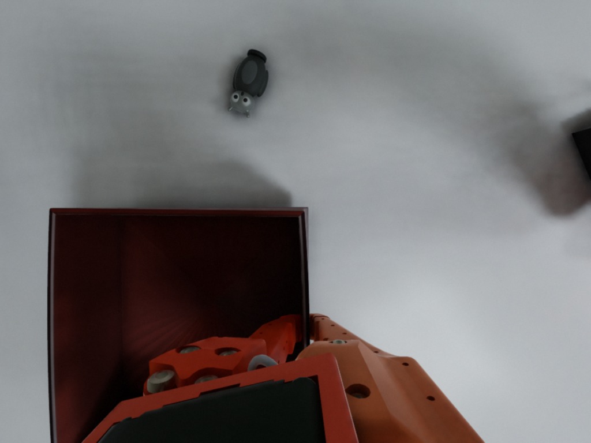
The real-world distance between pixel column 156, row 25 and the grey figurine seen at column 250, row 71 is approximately 0.08 m.
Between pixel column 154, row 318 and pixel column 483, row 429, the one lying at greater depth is pixel column 483, row 429.
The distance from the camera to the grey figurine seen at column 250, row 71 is 0.17 m.
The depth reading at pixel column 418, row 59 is 0.19 m.
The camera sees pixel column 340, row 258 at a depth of 0.19 m.
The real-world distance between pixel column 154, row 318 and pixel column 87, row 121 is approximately 0.14 m.
